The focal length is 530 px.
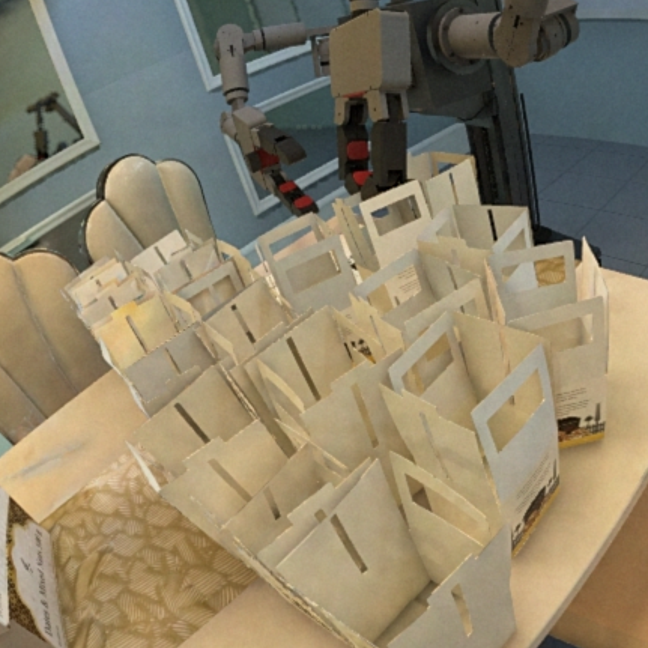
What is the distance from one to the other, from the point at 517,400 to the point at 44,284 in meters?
1.100

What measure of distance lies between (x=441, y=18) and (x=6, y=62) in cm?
170.3

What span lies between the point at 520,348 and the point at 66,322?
43.48 inches

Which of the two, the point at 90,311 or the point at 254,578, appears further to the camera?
the point at 90,311

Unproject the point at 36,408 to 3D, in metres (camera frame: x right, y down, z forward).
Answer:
(-0.726, 0.203, 1.183)

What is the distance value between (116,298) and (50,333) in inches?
20.67

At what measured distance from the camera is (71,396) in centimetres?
121.9

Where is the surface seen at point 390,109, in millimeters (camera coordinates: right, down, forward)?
(83, -288, 661)

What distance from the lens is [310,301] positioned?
2.250 ft

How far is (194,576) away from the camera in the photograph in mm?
555

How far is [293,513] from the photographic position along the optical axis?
1.071 feet

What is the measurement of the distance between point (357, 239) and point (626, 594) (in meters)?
0.631

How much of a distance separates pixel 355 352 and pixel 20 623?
487mm

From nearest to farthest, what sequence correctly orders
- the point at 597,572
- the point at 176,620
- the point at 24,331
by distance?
the point at 176,620 < the point at 597,572 < the point at 24,331

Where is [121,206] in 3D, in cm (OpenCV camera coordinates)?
(-52.9, -30.2, 127.8)

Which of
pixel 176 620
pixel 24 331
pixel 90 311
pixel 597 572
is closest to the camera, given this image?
pixel 176 620

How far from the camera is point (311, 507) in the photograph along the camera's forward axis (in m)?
0.334

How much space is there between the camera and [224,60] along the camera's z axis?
1281 millimetres

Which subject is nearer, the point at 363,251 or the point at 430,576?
the point at 430,576

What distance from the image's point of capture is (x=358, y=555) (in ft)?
1.256

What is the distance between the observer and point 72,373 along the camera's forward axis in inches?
47.70

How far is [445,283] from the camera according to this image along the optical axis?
560 mm

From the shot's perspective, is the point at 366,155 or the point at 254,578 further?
the point at 366,155
